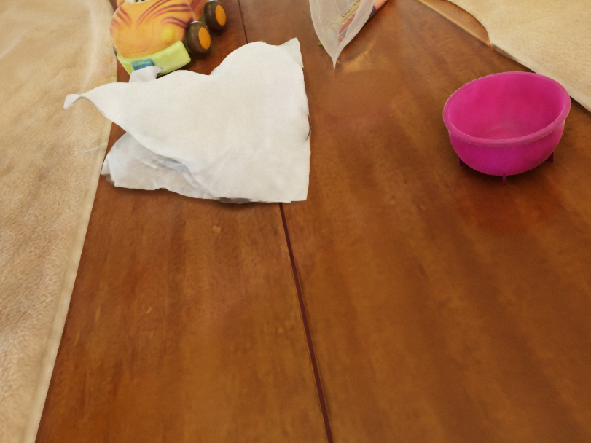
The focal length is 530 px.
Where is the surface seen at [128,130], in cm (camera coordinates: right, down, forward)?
(-11.7, -6.3, 36.4)

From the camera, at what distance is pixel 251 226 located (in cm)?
31.4

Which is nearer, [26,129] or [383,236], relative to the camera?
[383,236]

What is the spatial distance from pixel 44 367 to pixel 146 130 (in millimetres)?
172

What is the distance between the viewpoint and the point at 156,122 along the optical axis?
370mm

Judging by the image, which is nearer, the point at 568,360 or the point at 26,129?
the point at 568,360

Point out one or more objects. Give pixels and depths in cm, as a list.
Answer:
- white cloth (194, 154): 35.6 cm
- magenta bowl (523, 103): 29.5 cm

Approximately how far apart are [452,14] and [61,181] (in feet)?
1.076

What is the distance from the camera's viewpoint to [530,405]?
201mm

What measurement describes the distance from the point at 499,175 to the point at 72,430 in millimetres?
249

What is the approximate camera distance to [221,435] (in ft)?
0.749

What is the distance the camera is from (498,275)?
0.800 feet

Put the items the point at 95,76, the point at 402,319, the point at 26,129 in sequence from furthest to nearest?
the point at 95,76 → the point at 26,129 → the point at 402,319

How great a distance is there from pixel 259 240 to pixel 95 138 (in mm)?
216

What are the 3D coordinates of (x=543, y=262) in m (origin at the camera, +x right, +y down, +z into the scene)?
(0.112, 0.019, 0.241)

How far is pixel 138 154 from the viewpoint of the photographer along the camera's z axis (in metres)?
0.396

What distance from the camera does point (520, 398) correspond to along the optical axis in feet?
0.669

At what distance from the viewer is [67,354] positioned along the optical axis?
11.28 inches
